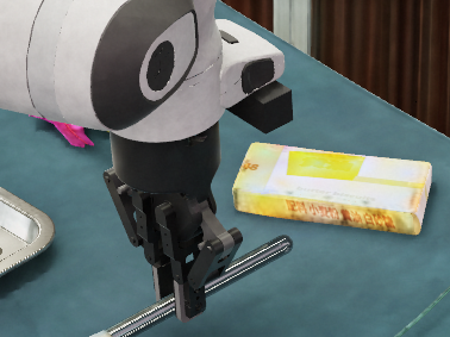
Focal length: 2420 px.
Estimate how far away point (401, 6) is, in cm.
217.0
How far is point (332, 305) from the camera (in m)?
1.79
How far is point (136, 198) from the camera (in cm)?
168.8
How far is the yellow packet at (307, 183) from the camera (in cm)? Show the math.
Actual span ≈ 15.1 cm
Edges: (237, 175), (427, 199)
Span in the image = √((427 − 237)² + (199 − 175)²) = 192 px
Distance = focal length × actual span ÷ span in the image = 2420 × 15.1 ÷ 192 = 190.3 cm
